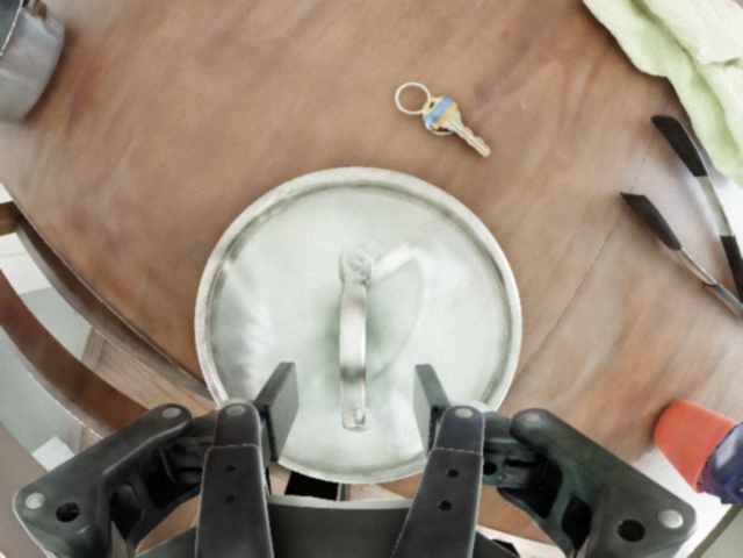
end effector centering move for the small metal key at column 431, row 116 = Right: 44 mm and up: 133 mm
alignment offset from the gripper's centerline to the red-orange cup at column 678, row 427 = Right: 296 mm and down: 107 mm
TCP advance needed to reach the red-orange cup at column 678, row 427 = 56 mm
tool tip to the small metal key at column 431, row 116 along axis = 85 mm
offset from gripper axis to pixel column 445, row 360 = Right: 47 mm and down: 11 mm
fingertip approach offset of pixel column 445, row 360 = 48 mm
